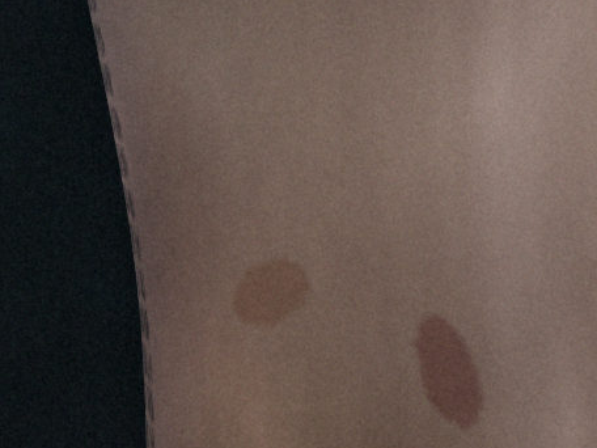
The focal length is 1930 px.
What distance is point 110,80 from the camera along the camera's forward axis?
5.71 inches

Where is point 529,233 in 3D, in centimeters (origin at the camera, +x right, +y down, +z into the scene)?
(1.5, 0.1, 12.6)

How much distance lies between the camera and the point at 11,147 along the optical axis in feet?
0.634

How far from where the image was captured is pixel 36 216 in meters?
0.194

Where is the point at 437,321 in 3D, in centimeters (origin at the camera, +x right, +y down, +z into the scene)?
(0.9, 0.7, 12.9)

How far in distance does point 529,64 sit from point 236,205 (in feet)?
0.077

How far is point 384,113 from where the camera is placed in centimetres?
12.6

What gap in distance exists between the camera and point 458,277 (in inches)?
5.02

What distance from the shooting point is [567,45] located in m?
0.123

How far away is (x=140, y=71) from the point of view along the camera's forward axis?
0.454 ft

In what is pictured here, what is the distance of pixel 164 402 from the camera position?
0.480 ft

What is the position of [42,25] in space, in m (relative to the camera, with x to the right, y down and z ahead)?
(-0.025, -0.019, 0.191)

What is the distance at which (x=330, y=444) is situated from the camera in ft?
0.436
